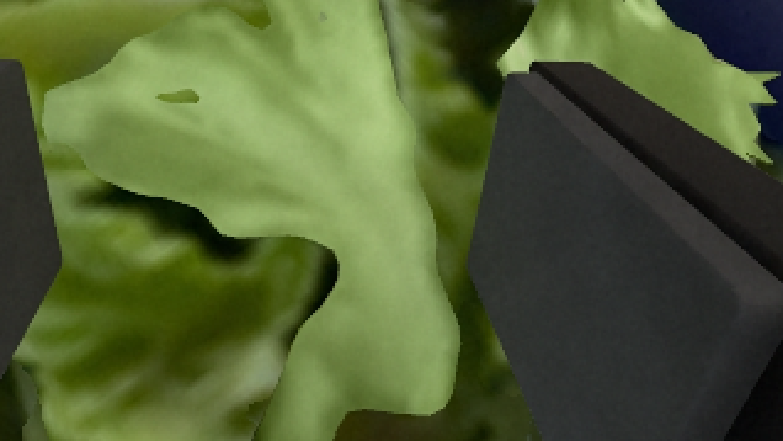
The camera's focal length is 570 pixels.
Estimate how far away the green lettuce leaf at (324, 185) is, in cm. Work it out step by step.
Real span ≈ 6.0 cm
Endpoints: (218, 7), (450, 394)
Span in pixels = √((450 − 218)² + (394 − 7)²) = 451 px
Depth = focal length × real span / span in pixels = 570 × 6.0 / 451 = 7.6 cm
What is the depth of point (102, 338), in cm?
7.5
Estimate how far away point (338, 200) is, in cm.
8.0
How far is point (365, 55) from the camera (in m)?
0.083
